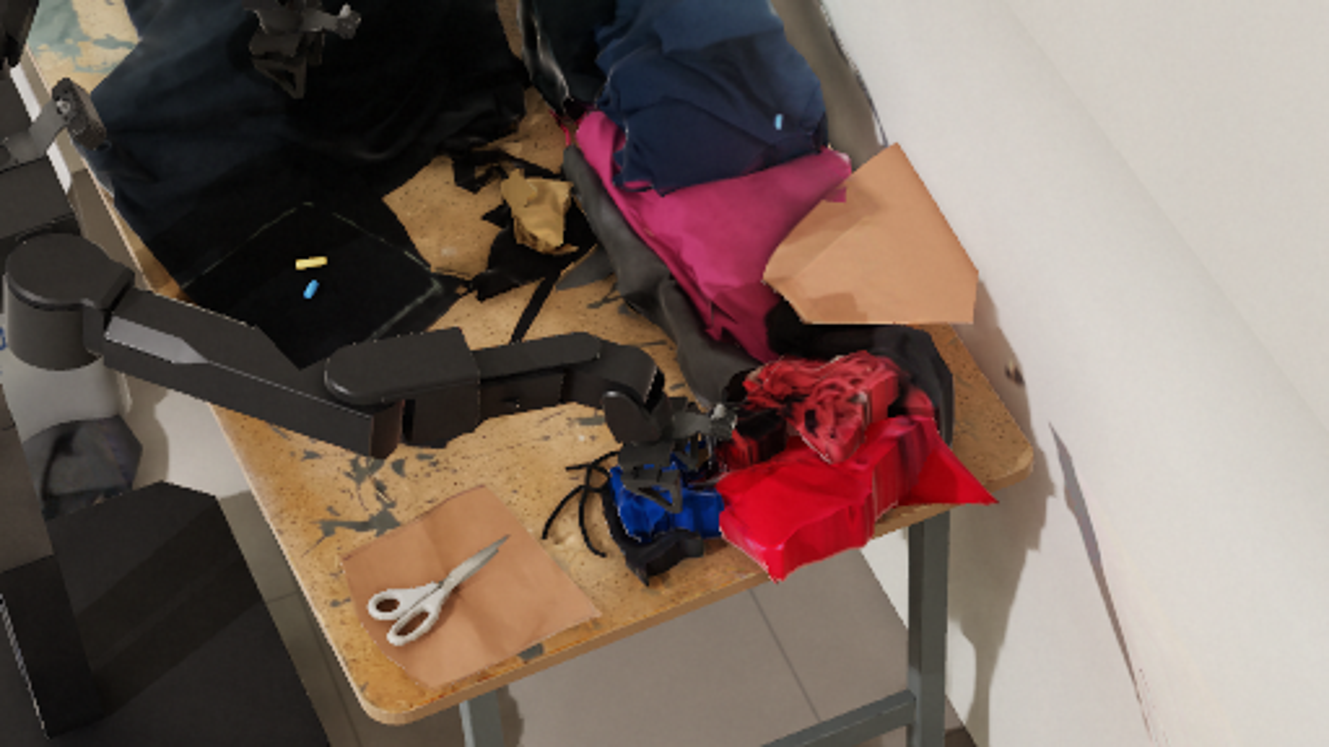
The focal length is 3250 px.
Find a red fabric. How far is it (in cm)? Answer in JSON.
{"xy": [790, 535], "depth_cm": 375.9}
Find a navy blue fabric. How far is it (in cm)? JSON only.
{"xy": [712, 86], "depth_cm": 410.6}
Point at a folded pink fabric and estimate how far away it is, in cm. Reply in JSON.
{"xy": [691, 224], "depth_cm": 405.5}
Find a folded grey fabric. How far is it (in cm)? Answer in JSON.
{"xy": [673, 307], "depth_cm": 403.0}
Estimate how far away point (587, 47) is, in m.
4.261
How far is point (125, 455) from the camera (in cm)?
496.8
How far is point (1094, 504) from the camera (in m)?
3.815
